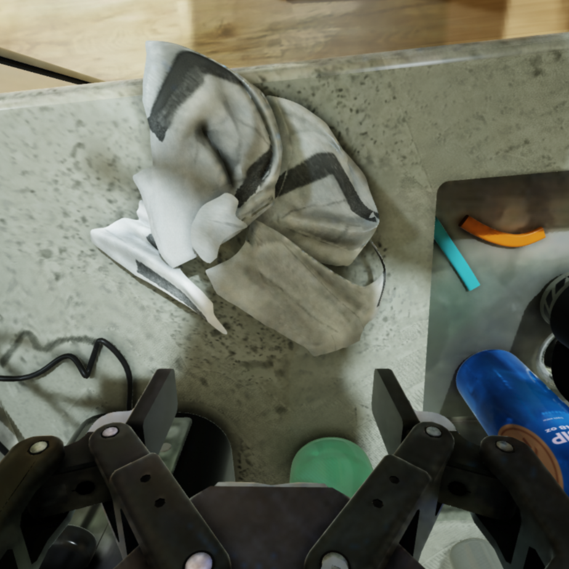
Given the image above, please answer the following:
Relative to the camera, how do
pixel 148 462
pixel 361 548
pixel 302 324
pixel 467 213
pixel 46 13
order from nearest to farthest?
pixel 361 548 < pixel 148 462 < pixel 302 324 < pixel 467 213 < pixel 46 13

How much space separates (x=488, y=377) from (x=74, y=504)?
0.486 metres

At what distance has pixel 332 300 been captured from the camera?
27.5cm

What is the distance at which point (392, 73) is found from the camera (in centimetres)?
25.7

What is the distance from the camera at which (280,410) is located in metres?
0.369

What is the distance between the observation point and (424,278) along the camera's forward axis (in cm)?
31.4

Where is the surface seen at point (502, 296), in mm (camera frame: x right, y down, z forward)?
(289, 16, 486)

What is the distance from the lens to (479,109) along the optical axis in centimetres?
26.5

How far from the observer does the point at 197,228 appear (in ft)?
0.806

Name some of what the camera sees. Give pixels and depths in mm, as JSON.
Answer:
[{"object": "striped cloth", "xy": [229, 137], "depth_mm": 239}, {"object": "teal strip", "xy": [459, 265], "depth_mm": 464}, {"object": "orange curved strip", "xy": [529, 236], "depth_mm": 448}]

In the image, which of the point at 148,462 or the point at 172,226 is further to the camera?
the point at 172,226

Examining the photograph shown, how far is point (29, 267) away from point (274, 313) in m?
0.223

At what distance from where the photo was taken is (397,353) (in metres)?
0.342

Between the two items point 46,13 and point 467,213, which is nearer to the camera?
point 467,213

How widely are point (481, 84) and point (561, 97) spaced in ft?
0.196

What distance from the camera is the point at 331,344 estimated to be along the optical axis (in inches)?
11.41

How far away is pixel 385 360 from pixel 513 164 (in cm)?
19.4

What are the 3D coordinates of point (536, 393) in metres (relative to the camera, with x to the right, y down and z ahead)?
(0.288, 0.124, 0.420)
